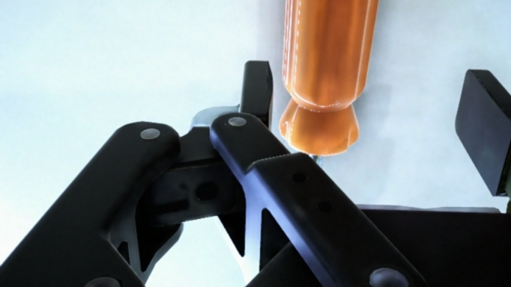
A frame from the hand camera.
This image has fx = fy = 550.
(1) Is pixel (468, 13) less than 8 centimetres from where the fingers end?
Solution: yes
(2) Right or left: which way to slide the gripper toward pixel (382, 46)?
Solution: right
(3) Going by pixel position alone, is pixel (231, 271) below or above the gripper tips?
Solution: below
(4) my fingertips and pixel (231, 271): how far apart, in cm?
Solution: 14.9 centimetres
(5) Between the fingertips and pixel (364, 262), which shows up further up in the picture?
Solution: the fingertips
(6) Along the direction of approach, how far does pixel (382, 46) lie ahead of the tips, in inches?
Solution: 1.4 inches
